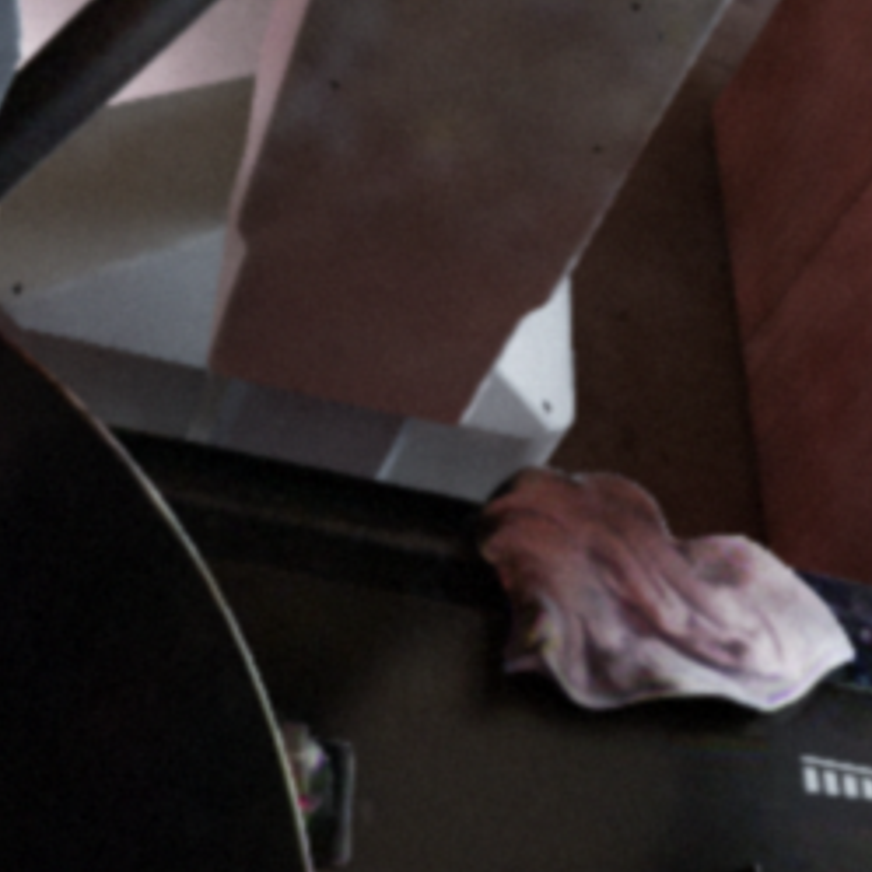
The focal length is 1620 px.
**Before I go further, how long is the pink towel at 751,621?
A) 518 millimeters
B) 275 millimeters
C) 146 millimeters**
C

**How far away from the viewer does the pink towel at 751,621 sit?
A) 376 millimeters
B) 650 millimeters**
B

